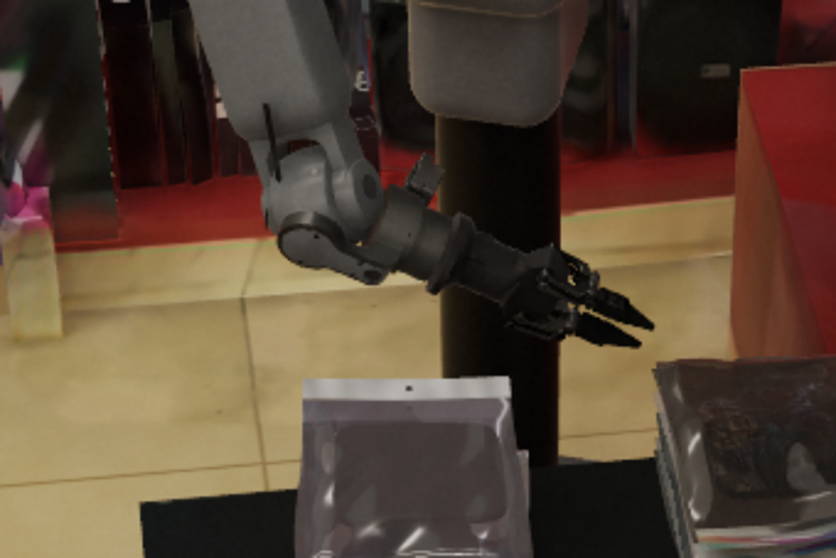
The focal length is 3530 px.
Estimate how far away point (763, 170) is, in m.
4.49
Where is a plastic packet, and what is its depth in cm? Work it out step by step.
Pixel: (374, 463)
Endpoints: (303, 479), (523, 476)
Apparent span = sqrt((523 - 303)^2 + (479 - 476)^2) = 220 px
Real span: about 18.5 cm
Depth = focal length * real span / apparent span = 3530 * 18.5 / 220 = 296.8 cm
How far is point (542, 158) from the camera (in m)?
3.64
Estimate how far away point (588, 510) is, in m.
3.06
